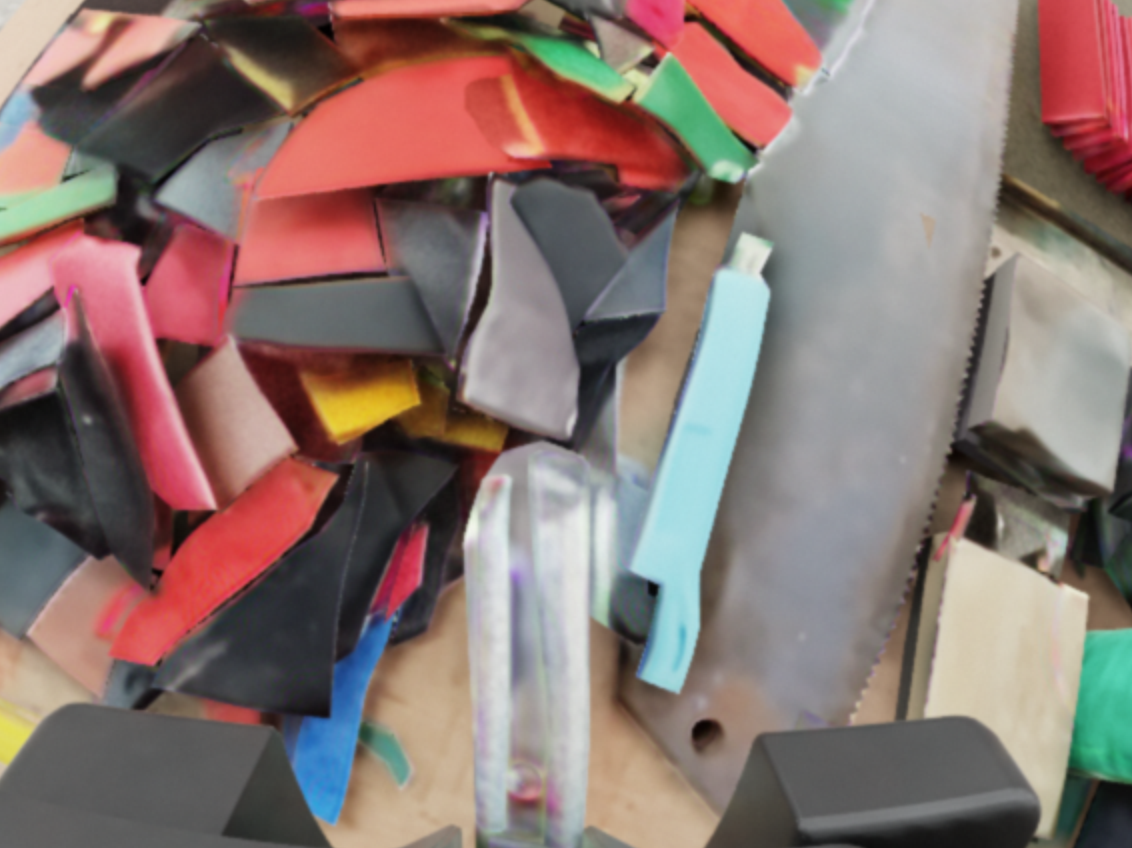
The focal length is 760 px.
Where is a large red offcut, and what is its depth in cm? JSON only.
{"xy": [433, 123], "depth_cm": 19.9}
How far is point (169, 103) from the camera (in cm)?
20.9
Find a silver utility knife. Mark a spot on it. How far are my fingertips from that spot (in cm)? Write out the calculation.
Where the fingertips would meet: at (516, 841), depth ≈ 14.7 cm
Silver utility knife: at (517, 611), depth ≈ 15.5 cm
Ahead = object depth - fingertip depth = 15.5 - 14.7 = 0.8 cm
Right of the fingertips ≈ 0.0 cm
Down from the fingertips ≈ -5.0 cm
Straight-line distance = sqrt(ahead^2 + right^2 + down^2) = sqrt(0.8^2 + 0.0^2 + (-5.0)^2) = 5.1 cm
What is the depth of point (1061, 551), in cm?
22.2
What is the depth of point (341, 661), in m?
0.211
